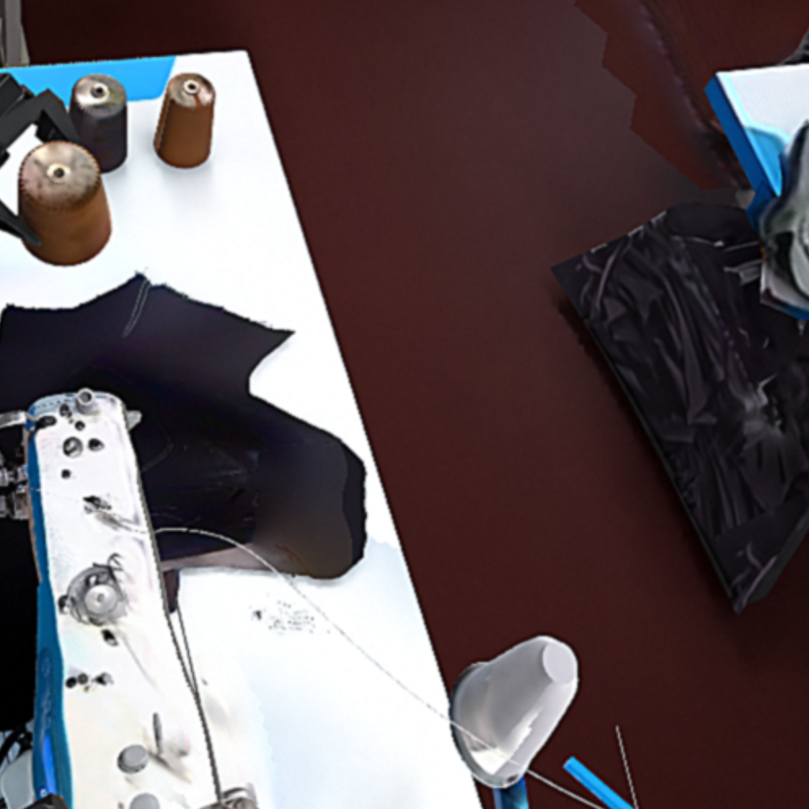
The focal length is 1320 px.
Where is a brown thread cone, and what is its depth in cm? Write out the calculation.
Position in the image: (67, 235)
Opposite edges: (18, 209), (107, 198)
Apparent span = sqrt((107 - 18)^2 + (209 - 198)^2) = 90 px
Actual span: about 7.7 cm
Depth = focal length * actual span / apparent span = 1320 * 7.7 / 90 = 112.9 cm
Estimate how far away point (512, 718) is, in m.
1.01
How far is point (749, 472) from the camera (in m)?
2.20
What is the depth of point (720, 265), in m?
2.28
